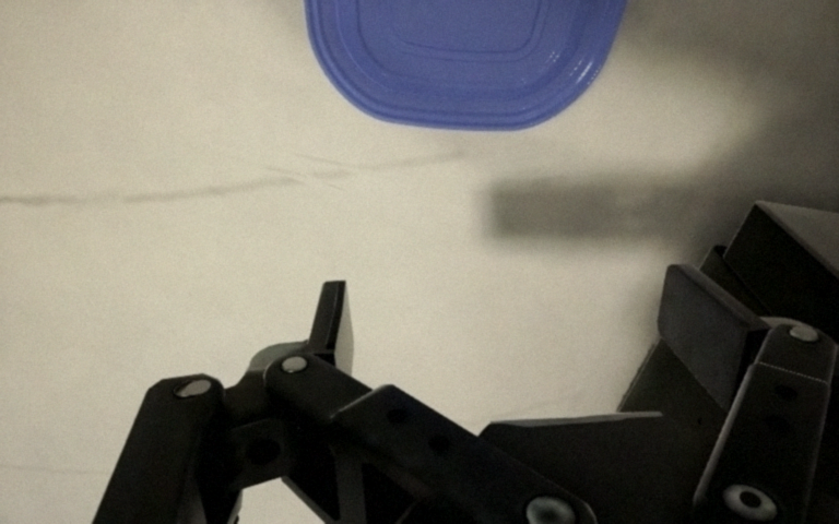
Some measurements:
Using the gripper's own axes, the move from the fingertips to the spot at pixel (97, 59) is 14 cm left, 6 cm up and 9 cm forward.
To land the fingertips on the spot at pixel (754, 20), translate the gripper 11 cm right, 7 cm up and 9 cm forward.
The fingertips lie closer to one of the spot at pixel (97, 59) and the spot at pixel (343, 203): the spot at pixel (343, 203).
